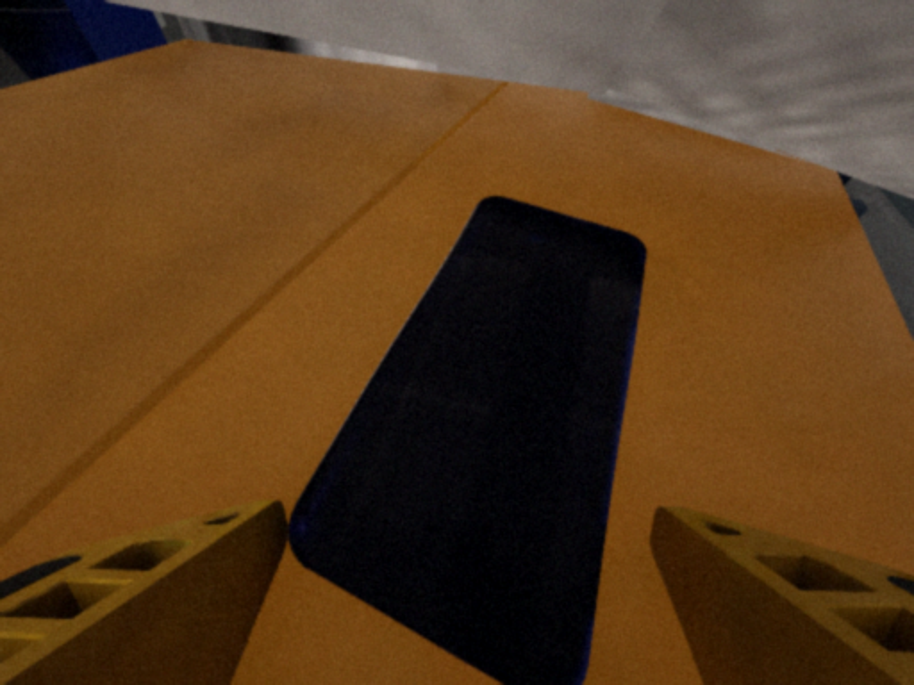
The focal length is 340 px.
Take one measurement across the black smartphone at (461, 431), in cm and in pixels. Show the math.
Actual size ≈ 16.6 cm
Endpoints: (431, 643), (495, 196)
Size in the image = √((495 − 431)² + (643 − 196)²) = 452 px
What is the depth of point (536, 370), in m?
0.117
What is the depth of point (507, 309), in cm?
13.1
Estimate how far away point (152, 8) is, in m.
0.227
